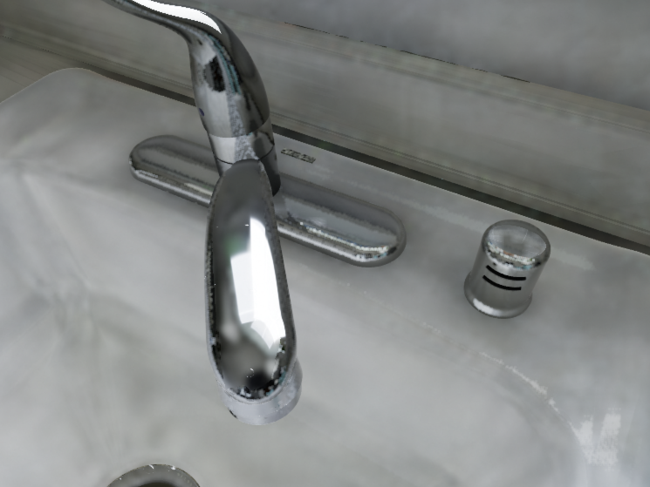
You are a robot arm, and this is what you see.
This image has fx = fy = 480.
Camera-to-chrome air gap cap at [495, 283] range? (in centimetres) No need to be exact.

29 cm

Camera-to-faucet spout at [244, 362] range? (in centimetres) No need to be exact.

13 cm

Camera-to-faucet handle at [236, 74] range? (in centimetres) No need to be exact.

31 cm

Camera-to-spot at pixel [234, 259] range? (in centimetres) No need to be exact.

16 cm

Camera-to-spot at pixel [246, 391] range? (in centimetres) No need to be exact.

13 cm

